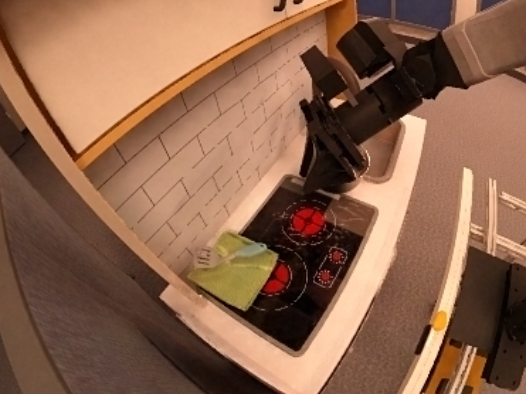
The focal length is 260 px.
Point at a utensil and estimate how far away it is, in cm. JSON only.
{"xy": [244, 254], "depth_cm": 38.0}
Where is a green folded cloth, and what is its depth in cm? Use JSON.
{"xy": [244, 285], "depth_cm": 35.6}
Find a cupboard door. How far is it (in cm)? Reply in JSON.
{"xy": [68, 50], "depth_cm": 12.4}
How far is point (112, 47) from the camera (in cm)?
14.8
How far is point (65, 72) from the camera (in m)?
0.129
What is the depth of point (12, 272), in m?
0.169
